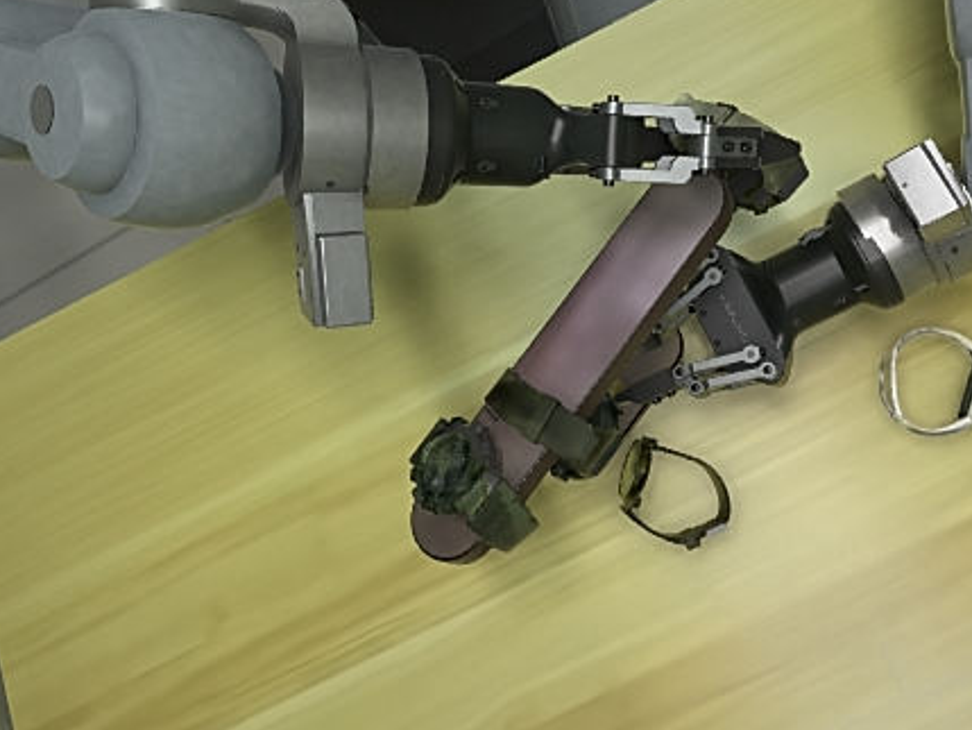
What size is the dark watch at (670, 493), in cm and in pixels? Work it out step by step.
Physical size: about 7.6 cm
Endpoints: (620, 471), (729, 520)
Size in pixels = sqrt((729 - 620)^2 + (520 - 471)^2) = 120 px
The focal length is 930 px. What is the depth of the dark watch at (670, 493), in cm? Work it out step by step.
Depth = focal length * physical size / size in pixels = 930 * 7.6 / 120 = 58.9 cm
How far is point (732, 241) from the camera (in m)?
0.639
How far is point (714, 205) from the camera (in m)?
0.489
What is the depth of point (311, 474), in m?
0.648
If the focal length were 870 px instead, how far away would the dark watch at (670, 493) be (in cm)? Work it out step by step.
Depth = focal length * physical size / size in pixels = 870 * 7.6 / 120 = 55.1 cm
